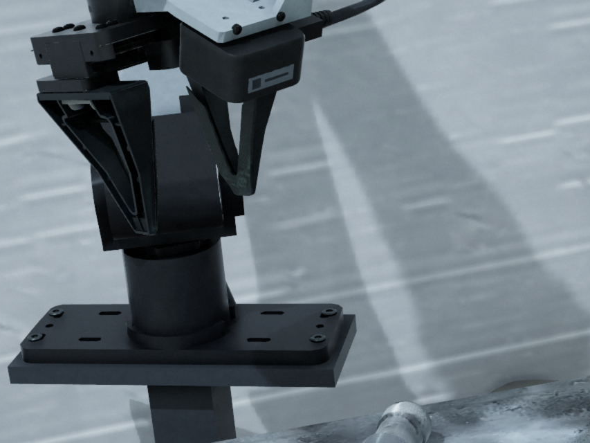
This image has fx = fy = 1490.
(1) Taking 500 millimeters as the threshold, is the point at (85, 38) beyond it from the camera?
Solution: Yep.
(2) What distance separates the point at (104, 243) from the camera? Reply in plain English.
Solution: From the viewpoint of this photo, the point at (104, 243) is 902 millimeters away.
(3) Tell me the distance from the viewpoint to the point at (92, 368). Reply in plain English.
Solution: In this image, the depth of the point at (92, 368) is roughly 925 millimeters.
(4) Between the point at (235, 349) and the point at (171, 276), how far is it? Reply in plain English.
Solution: A straight line from the point at (171, 276) to the point at (235, 349) would be 60 millimeters long.
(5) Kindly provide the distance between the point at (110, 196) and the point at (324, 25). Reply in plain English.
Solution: The point at (110, 196) and the point at (324, 25) sit about 238 millimeters from each other.
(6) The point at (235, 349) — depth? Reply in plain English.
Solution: The camera sees the point at (235, 349) at a depth of 906 millimeters.
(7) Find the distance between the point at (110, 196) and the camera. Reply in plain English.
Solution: Seen from the camera, the point at (110, 196) lies at a depth of 861 millimeters.
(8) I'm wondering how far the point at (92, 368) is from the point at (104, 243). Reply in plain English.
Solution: As the crow flies, the point at (104, 243) to the point at (92, 368) is 82 millimeters.
